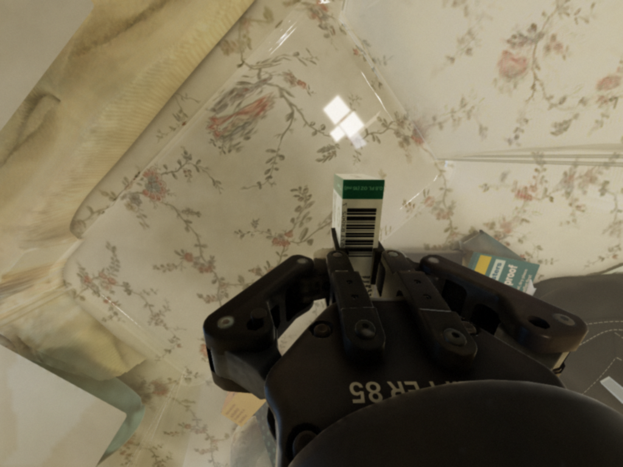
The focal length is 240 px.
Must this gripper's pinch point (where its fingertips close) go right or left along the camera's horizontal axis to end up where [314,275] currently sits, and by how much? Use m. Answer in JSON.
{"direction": "left", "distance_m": 0.025}

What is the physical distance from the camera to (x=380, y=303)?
0.10 metres

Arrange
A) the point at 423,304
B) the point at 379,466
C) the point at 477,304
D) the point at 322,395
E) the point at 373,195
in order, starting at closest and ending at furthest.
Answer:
1. the point at 379,466
2. the point at 322,395
3. the point at 423,304
4. the point at 477,304
5. the point at 373,195

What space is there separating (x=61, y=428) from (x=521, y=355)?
0.39m

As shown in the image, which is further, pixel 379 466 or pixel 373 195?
pixel 373 195

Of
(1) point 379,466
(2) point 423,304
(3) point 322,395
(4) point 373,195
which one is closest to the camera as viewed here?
(1) point 379,466

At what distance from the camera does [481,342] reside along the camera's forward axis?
78 millimetres

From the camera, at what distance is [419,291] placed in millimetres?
90

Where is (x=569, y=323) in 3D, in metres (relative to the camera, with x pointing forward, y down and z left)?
(0.081, 0.030, -0.086)

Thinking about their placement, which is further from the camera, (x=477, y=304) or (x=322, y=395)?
(x=477, y=304)

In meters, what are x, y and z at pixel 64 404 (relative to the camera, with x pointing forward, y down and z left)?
(0.253, 0.177, 0.256)

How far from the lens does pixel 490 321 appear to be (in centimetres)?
11.0

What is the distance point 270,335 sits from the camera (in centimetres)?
7.9

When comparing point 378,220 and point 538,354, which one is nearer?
point 538,354

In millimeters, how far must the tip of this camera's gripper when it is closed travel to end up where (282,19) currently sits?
263

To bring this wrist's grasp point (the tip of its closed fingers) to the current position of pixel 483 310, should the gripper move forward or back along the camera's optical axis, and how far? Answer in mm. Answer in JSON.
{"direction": "back", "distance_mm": 59}

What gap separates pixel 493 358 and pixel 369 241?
7.5 centimetres

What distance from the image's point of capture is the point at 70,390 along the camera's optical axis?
0.859 feet

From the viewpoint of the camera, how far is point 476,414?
3.4cm

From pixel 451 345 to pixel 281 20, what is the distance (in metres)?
0.34

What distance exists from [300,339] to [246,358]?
0.02 m

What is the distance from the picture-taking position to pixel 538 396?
3.6 centimetres

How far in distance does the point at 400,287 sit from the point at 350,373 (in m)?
0.04

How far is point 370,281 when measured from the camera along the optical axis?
0.14 meters

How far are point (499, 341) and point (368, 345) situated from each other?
46 millimetres

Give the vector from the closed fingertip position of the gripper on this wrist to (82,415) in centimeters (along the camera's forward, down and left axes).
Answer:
(8.6, 18.7, 26.8)

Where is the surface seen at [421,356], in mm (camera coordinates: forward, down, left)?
(73, 37, -33)
